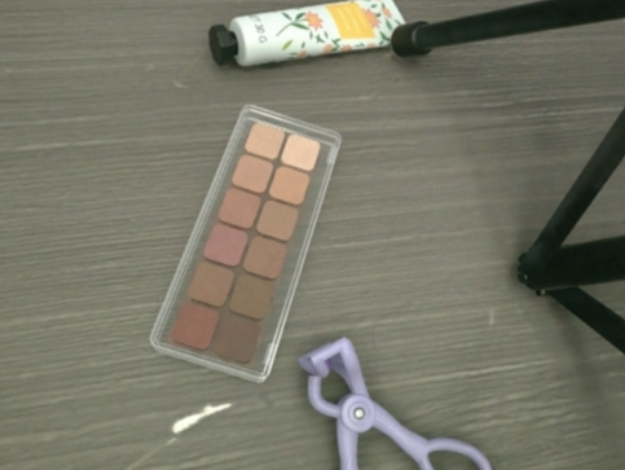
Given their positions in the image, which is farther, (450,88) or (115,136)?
(450,88)

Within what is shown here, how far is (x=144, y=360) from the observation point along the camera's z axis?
260 mm

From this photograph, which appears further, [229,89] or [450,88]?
[450,88]

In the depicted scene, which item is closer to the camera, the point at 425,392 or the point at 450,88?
the point at 425,392

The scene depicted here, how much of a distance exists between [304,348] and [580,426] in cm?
13.1

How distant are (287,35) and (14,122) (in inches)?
5.56

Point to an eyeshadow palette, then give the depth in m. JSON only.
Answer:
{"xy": [237, 225], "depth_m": 0.274}

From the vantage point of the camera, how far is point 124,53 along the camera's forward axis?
315 mm

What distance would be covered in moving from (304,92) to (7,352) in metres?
0.188

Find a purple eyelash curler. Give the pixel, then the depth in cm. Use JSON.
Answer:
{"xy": [357, 417], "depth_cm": 24.6}

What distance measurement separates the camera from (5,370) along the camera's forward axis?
0.823 feet

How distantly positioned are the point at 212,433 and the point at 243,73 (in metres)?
0.182

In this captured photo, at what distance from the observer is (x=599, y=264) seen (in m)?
0.247

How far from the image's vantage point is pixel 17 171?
283mm

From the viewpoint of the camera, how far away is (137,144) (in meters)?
0.296

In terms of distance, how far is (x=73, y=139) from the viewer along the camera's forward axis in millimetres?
293

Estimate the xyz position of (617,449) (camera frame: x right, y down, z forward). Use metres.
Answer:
(0.138, 0.097, 0.273)

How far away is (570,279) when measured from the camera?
0.264 meters

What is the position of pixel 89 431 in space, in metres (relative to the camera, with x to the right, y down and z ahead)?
(-0.090, 0.079, 0.247)
